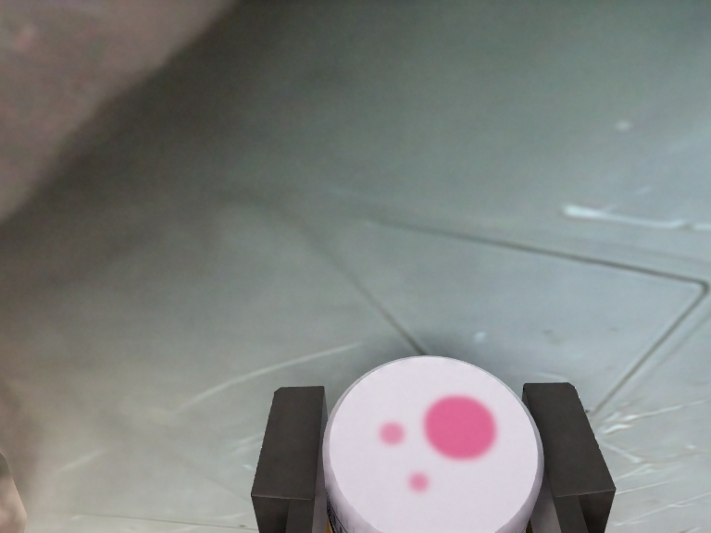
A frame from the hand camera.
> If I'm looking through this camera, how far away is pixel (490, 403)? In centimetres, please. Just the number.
8.8
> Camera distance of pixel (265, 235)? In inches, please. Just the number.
3.6
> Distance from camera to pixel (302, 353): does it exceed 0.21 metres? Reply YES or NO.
NO.
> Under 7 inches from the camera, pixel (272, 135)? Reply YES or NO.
YES.
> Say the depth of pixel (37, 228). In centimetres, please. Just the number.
9.3
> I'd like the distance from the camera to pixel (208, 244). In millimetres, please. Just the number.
94
